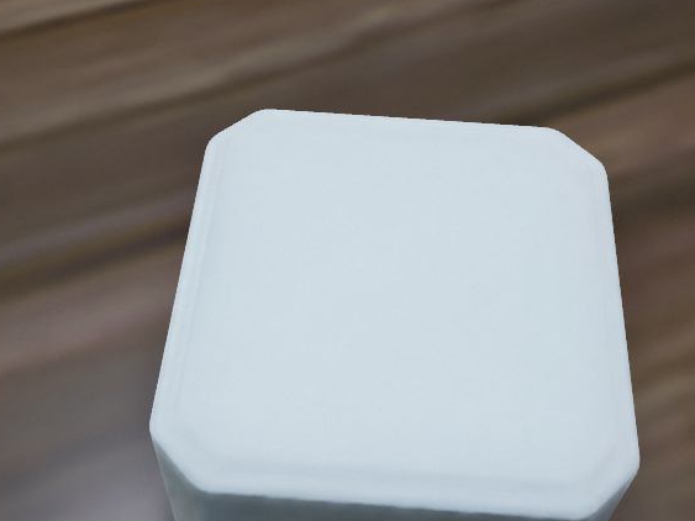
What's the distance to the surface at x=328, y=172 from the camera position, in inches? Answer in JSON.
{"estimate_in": 4.6}
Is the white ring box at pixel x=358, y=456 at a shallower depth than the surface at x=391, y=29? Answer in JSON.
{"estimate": true}
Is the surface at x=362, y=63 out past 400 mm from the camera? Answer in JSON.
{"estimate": false}
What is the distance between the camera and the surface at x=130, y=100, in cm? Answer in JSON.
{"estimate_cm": 18.2}
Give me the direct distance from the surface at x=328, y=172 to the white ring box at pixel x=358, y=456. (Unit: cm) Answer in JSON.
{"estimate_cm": 3.6}
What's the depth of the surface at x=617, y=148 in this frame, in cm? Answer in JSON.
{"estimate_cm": 17.8}
